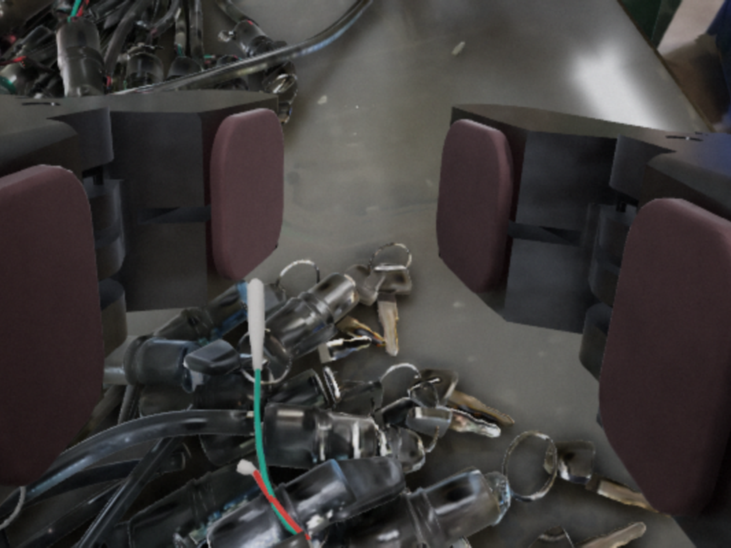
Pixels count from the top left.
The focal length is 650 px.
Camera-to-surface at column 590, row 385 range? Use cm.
roughly 30.2 cm

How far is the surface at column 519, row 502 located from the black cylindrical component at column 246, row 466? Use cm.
roughly 11.8 cm

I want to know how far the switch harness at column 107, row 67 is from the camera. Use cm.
roughly 41.9 cm

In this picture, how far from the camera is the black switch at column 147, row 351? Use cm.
roughly 29.6 cm

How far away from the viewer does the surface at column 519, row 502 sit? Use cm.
roughly 27.8 cm

